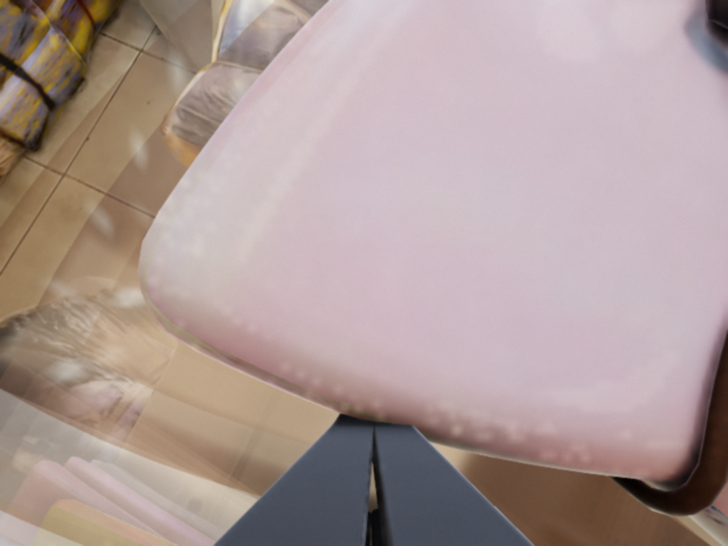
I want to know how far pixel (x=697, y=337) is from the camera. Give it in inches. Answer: 3.4
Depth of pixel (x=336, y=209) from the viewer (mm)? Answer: 80
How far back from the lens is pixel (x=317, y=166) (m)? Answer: 0.082
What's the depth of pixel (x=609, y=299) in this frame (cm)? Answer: 8.6
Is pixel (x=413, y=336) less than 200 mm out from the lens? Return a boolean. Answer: true
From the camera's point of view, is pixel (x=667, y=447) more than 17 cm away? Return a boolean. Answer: false
